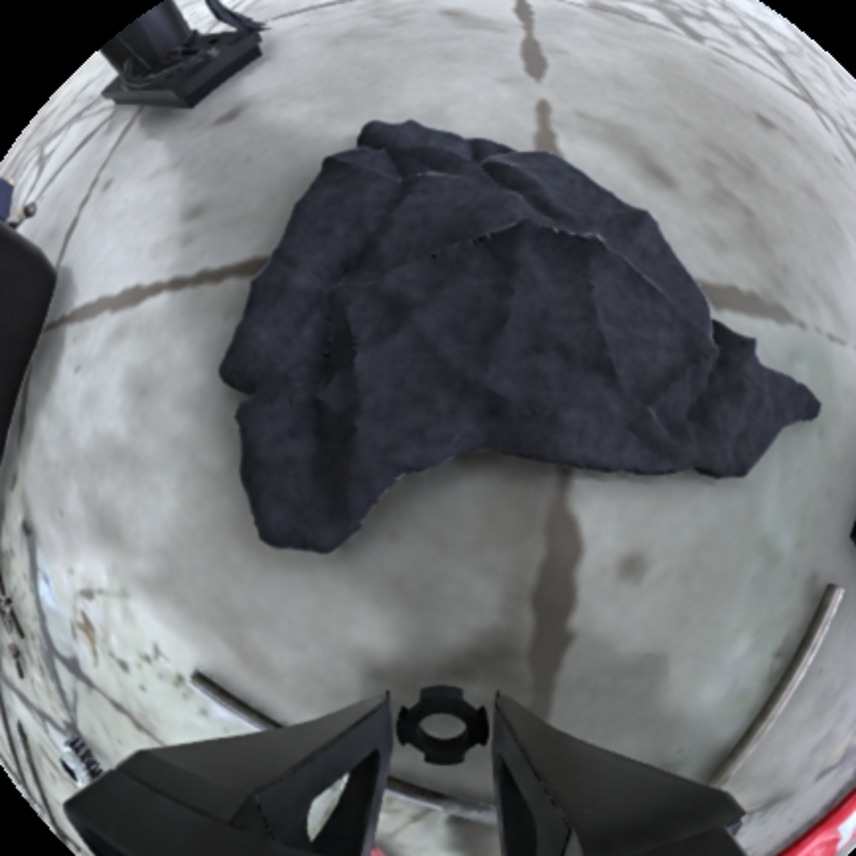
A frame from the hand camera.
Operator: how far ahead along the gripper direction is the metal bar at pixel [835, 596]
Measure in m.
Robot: Approx. 0.012 m
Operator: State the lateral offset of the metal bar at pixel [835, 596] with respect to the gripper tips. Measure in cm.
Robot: Right 17.0 cm
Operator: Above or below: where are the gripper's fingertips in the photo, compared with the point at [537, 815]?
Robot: Above
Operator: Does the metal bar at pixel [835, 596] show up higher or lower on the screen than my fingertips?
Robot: Higher
